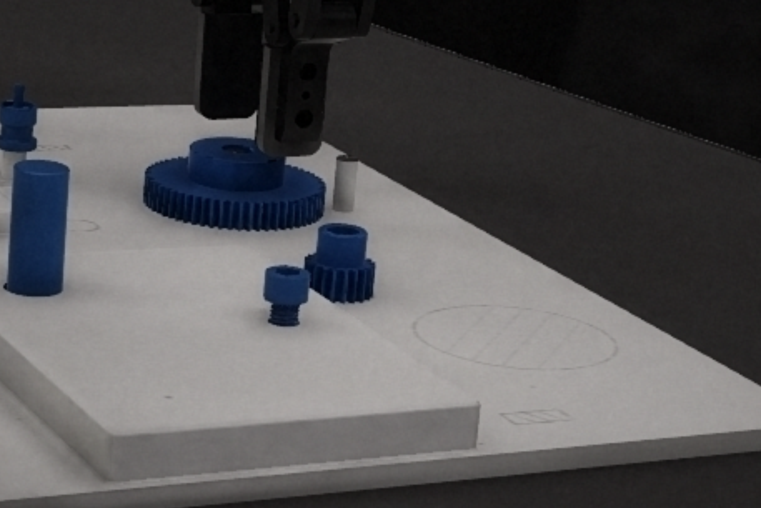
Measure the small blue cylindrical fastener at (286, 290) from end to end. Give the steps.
True size ~ 1.8 cm
Edge pixels: (286, 264), (286, 326)
Size in pixels = 326 - 264 = 62 px
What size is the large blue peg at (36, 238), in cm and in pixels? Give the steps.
True size ~ 3.9 cm
Edge pixels: (34, 296), (41, 159)
Size in pixels = sqrt((41 - 34)**2 + (296 - 159)**2) = 137 px
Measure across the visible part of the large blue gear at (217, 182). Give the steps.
True size ~ 6.2 cm
Edge pixels: (145, 176), (326, 191)
Size in pixels = sqrt((326 - 145)**2 + (191 - 176)**2) = 182 px
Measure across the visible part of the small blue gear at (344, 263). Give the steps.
True size ~ 2.2 cm
Edge pixels: (305, 259), (376, 267)
Size in pixels = sqrt((376 - 305)**2 + (267 - 259)**2) = 71 px
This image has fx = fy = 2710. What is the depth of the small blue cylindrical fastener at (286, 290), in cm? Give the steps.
Distance = focal length * true size / size in pixels = 2710 * 1.8 / 62 = 78.7 cm
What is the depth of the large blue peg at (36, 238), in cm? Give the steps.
Distance = focal length * true size / size in pixels = 2710 * 3.9 / 137 = 77.1 cm
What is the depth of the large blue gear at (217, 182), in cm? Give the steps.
Distance = focal length * true size / size in pixels = 2710 * 6.2 / 182 = 92.3 cm
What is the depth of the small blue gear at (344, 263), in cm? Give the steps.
Distance = focal length * true size / size in pixels = 2710 * 2.2 / 71 = 84.0 cm
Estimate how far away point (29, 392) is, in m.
0.72
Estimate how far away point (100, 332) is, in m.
0.74
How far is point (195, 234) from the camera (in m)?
0.90
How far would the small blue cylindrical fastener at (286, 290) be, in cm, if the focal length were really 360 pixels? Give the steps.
Distance = focal length * true size / size in pixels = 360 * 1.8 / 62 = 10.5 cm
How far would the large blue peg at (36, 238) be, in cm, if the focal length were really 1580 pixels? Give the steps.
Distance = focal length * true size / size in pixels = 1580 * 3.9 / 137 = 45.0 cm
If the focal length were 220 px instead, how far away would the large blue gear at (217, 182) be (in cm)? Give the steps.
Distance = focal length * true size / size in pixels = 220 * 6.2 / 182 = 7.5 cm
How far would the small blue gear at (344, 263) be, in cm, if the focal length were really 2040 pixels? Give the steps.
Distance = focal length * true size / size in pixels = 2040 * 2.2 / 71 = 63.2 cm
